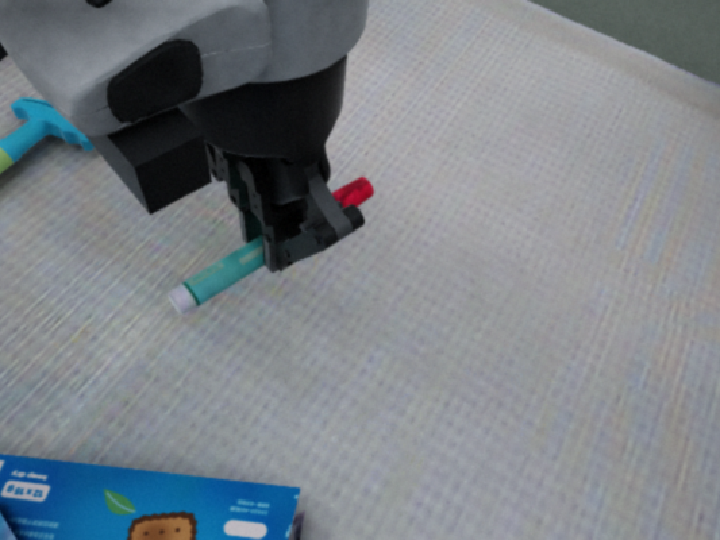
**Question:** Straight-line distance, the surface at [297, 288] to the surface at [177, 409]?
a) 8.1 centimetres
b) 12.4 centimetres
**Answer:** b

**Question:** For this image, determine the depth of the surface at [295, 114].
a) 45.1 centimetres
b) 24.6 centimetres
**Answer:** b

**Question:** closest to cam between the surface at [635, 478] and the surface at [253, 61]?
a) the surface at [253, 61]
b) the surface at [635, 478]
**Answer:** a

**Question:** Can you tell how far the surface at [177, 409] is from the camera?
a) 72.0 centimetres
b) 41.8 centimetres
**Answer:** b

**Question:** What's the depth to the surface at [297, 288]?
a) 47.7 centimetres
b) 98.2 centimetres
**Answer:** a

**Question:** In this picture, how far from the camera is the surface at [142, 164]?
a) 43.0 centimetres
b) 19.8 centimetres
**Answer:** b

**Question:** Depth to the surface at [241, 39], please.
a) 19.8 centimetres
b) 13.7 centimetres
**Answer:** a

